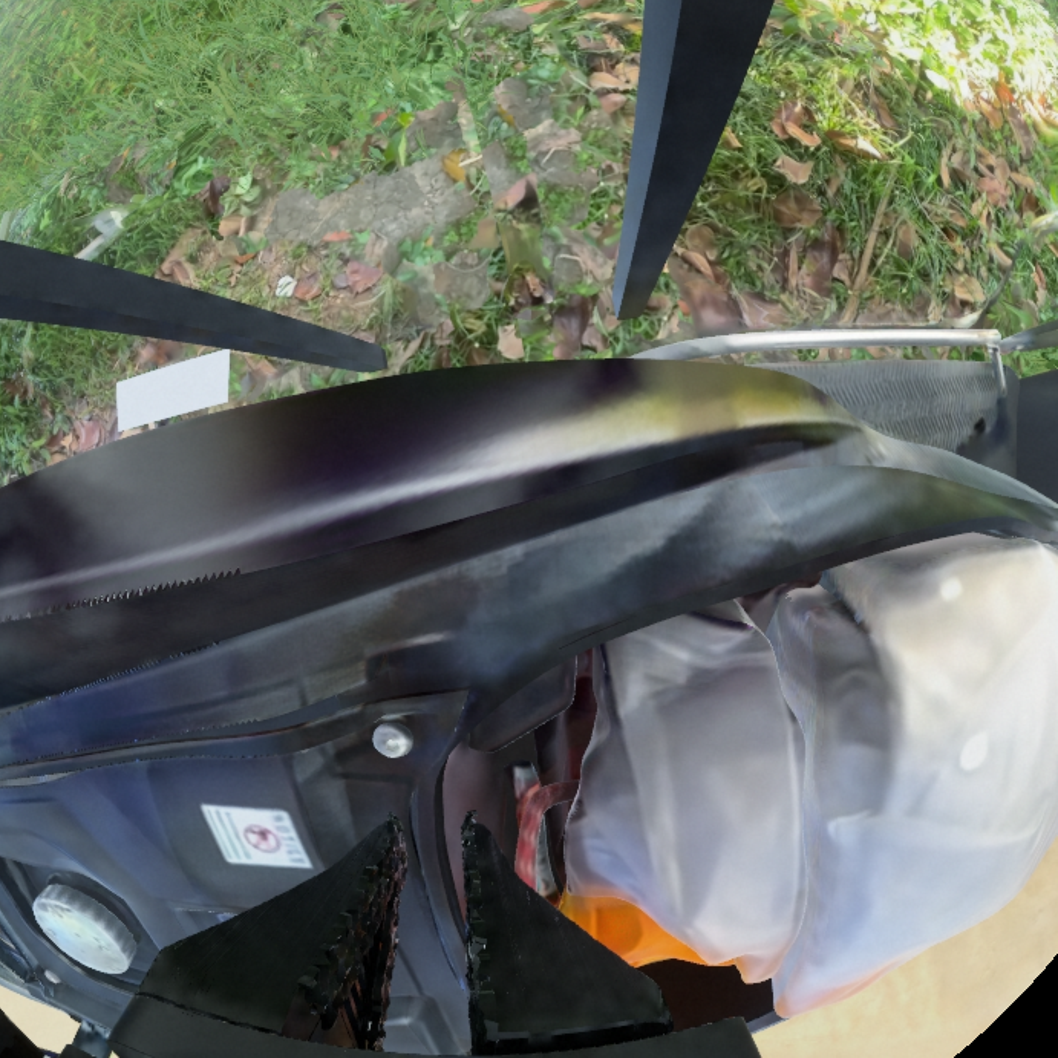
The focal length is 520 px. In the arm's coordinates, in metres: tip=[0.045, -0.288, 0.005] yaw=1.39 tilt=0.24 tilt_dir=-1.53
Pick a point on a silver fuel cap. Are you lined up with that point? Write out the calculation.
Silver fuel cap: pixel (111, 937)
Spot straight below the gripper: (491, 701)
Error right in the picture ≈ -0.169 m
Error up in the picture ≈ -0.145 m
Picture right, in the arm's axes = (cos(yaw), sin(yaw)) = (cos(1.39), sin(1.39)) = (0.180, 0.984)
Picture up, in the arm's axes = (-sin(yaw), cos(yaw)) = (-0.984, 0.180)
Move = error right × picture right + error up × picture up = -0.169 × (0.180, 0.984) + (-0.145) × (-0.984, 0.180) = (0.112, -0.192) m
Goal = tip + move = (0.045, -0.288) + (0.112, -0.192) = (0.157, -0.480) m
Length of the move = √(0.112² + (-0.192)²) = 0.222 m
Lined up (within 0.02 m)? 0.222 ≥ 0.02, so no
